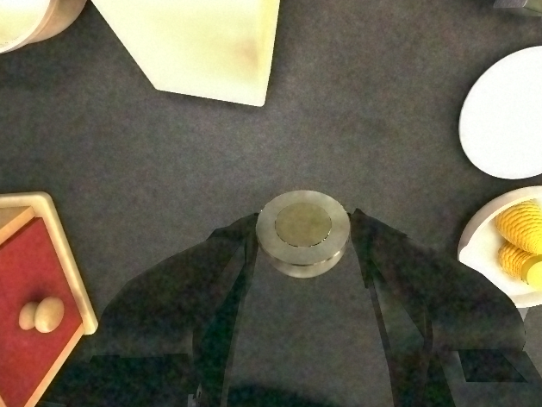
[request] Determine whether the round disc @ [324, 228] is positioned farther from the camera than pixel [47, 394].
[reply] Nope
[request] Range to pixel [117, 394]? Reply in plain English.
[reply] Maybe 7.6 cm.
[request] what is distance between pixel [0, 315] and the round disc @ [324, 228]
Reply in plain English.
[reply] Best guess: 25.1 cm.
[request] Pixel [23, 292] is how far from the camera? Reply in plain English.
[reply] It's 29.4 cm away.
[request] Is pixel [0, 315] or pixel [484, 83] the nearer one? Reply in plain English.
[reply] Pixel [484, 83] is in front.
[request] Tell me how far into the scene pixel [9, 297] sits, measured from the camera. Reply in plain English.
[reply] Its depth is about 28.1 cm.
